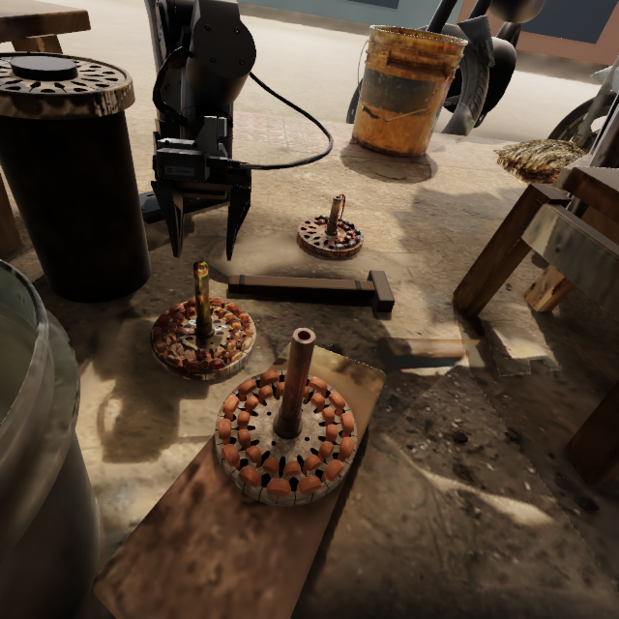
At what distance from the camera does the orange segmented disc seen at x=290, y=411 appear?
The orange segmented disc seen at x=290, y=411 is at a depth of 30.9cm.
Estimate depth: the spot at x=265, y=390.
Relative to the camera, the spot at x=265, y=390 sits at a depth of 35.5cm.
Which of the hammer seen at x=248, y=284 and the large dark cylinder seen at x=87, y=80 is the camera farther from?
Of the two, the hammer seen at x=248, y=284 and the large dark cylinder seen at x=87, y=80, the farther is the hammer.
